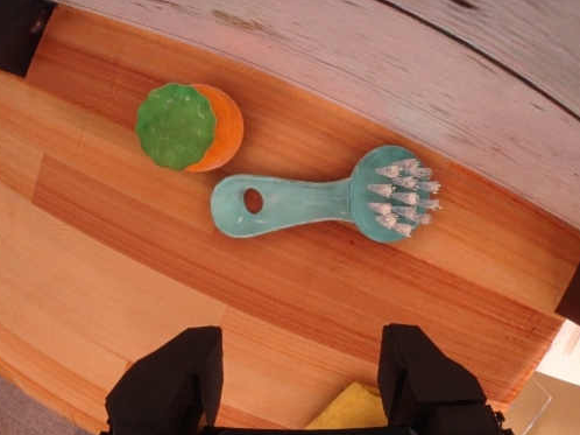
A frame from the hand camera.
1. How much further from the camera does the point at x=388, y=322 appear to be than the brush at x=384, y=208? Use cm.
4.1
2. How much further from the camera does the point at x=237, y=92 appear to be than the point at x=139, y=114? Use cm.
3.9
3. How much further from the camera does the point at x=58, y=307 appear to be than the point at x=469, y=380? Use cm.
10.9
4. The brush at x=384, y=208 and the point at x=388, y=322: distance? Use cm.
7.0
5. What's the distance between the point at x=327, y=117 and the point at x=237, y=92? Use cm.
4.2
